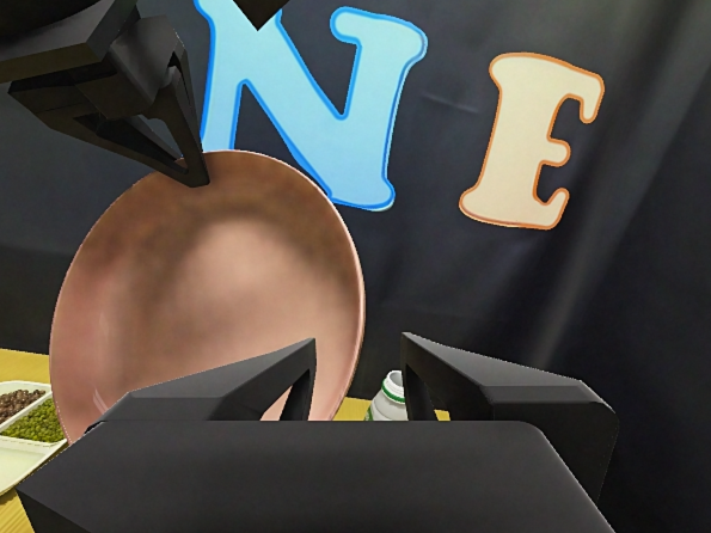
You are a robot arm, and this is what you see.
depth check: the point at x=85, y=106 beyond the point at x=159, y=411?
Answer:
yes
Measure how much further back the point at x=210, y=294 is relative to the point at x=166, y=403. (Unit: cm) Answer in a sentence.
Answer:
Depth difference is 15.7 centimeters.
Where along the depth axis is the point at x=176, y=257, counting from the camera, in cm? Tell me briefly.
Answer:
Close to 21.9 centimeters.
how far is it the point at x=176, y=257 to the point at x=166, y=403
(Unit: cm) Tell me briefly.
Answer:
~20.1 centimeters
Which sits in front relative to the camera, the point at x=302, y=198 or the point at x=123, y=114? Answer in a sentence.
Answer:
The closer one is the point at x=123, y=114.
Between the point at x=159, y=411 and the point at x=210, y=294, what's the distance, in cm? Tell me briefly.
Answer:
About 17.3 centimeters apart.
